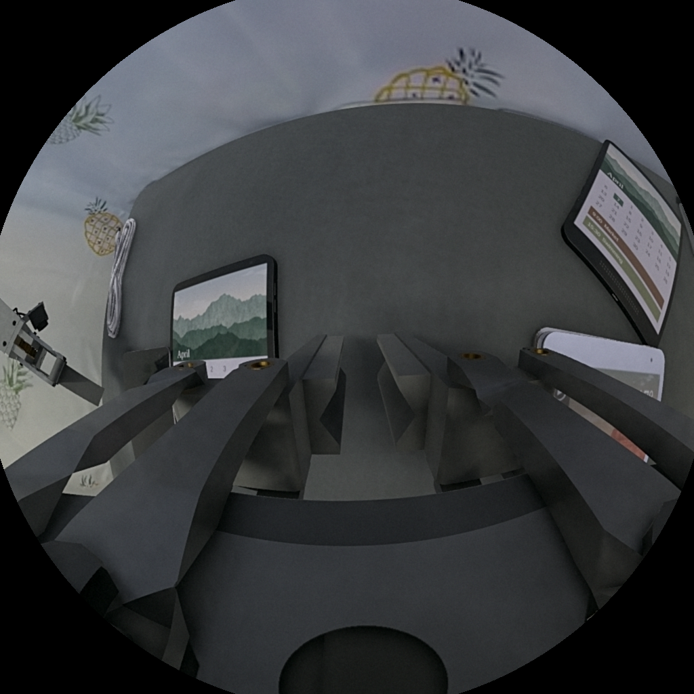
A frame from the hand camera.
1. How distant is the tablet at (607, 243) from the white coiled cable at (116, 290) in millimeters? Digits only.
565
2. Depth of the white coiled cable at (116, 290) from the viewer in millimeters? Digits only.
257
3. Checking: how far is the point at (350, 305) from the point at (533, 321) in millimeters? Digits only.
124
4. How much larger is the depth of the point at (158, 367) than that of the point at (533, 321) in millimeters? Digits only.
85
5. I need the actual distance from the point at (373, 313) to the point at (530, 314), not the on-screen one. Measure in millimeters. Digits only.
106
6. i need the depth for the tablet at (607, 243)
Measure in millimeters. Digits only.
104
